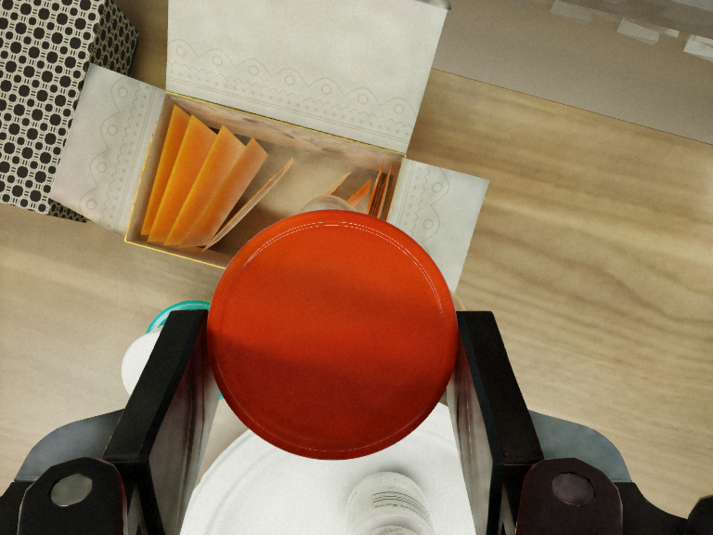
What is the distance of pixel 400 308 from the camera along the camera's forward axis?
11.6 cm

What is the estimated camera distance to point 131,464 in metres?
0.090

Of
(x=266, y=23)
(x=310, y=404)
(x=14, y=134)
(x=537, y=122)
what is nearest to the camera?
(x=310, y=404)

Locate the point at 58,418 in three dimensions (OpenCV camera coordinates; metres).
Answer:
(-0.168, 0.085, 0.379)

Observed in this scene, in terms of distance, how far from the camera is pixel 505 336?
376 millimetres

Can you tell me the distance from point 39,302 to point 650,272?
0.342 m

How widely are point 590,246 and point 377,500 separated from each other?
18.0cm

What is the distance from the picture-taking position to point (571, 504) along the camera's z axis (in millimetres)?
80

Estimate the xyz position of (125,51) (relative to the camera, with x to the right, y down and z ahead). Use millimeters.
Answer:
(-121, -113, 353)

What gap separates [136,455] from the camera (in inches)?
3.53

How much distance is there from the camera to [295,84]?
0.929 feet

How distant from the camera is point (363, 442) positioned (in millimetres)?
116

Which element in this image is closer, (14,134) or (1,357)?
(14,134)

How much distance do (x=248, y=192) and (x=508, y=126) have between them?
149mm

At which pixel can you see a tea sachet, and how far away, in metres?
(216,212), 0.325 metres

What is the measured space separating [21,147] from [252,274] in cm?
24.8

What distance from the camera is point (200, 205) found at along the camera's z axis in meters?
0.325

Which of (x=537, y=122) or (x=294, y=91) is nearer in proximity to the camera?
(x=294, y=91)
